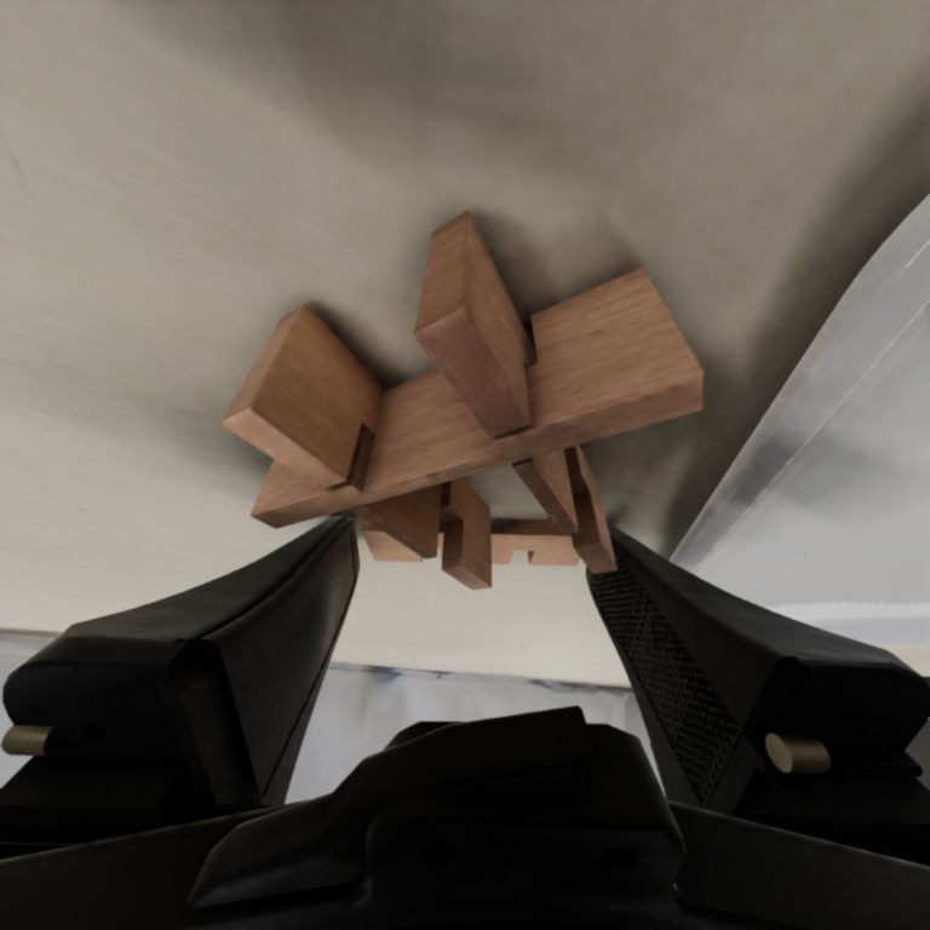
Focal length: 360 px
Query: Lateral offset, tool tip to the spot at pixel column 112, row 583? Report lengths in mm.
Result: 180 to the left
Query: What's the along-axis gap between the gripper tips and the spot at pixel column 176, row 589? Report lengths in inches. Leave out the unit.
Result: 1.9
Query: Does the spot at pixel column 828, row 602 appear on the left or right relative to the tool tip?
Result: right
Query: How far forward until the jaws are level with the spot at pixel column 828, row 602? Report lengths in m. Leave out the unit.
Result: 0.030
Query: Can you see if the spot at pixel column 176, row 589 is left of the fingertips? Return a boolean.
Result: true
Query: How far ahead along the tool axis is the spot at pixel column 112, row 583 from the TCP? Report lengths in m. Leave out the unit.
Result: 0.044
